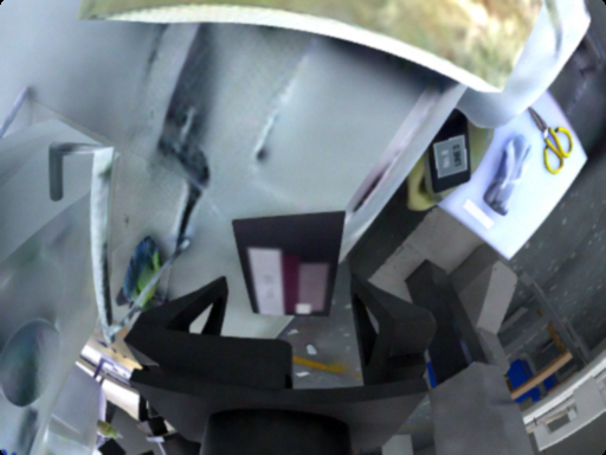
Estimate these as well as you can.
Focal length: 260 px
**Question:** Can you tell if the point at (68, 218) is closer to the camera than the point at (483, 165)?
**Answer:** yes

**Question:** What's the distance from my viewpoint to the dark card near (295, 264)?
**Answer:** 17.6 cm

**Question:** Give the depth of the yellow scissors near (540, 126) relative to the camera.
**Answer:** 31.8 cm

**Question:** Distance of the flat white strip near (479, 212) from the lens?
**Answer:** 43.1 cm

**Question:** between the point at (359, 289) and the point at (488, 193) which is further from camera
**Answer:** the point at (488, 193)

